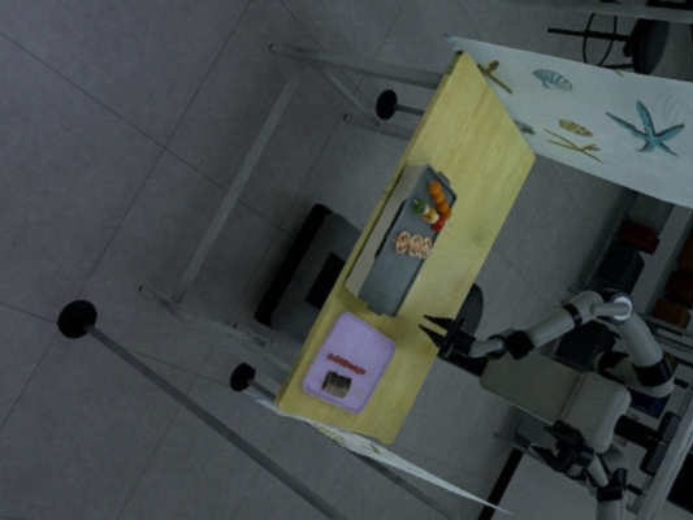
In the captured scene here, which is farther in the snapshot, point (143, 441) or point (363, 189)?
point (363, 189)

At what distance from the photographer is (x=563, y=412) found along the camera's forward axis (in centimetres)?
201.9

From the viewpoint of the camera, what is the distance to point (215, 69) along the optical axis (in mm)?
2143

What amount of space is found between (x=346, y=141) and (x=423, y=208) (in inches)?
40.89

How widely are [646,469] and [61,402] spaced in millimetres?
1679

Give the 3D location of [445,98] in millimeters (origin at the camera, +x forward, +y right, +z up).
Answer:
(1792, 250, 410)

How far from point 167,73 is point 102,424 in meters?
1.128

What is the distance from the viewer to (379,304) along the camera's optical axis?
5.765ft

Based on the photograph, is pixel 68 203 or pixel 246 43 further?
pixel 246 43

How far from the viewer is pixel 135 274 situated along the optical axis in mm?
2173

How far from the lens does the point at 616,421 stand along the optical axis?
197.1 centimetres

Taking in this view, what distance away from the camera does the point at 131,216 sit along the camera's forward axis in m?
2.094

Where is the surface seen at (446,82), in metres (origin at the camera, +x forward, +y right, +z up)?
(1.776, 0.251, 0.445)

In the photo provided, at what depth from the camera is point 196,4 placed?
202.5 cm

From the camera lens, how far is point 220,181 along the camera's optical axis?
90.51 inches

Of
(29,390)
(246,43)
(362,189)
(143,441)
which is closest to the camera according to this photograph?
(29,390)

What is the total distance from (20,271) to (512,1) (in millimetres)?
1434

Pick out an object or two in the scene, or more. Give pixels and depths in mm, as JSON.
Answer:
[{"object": "dark grey griddle pan", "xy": [399, 280], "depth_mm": 1790}, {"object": "purple tray", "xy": [371, 347], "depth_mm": 1905}, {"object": "dark chunk skewer", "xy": [339, 385], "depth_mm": 1824}, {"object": "mixed vegetable skewer", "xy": [424, 212], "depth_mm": 1734}]
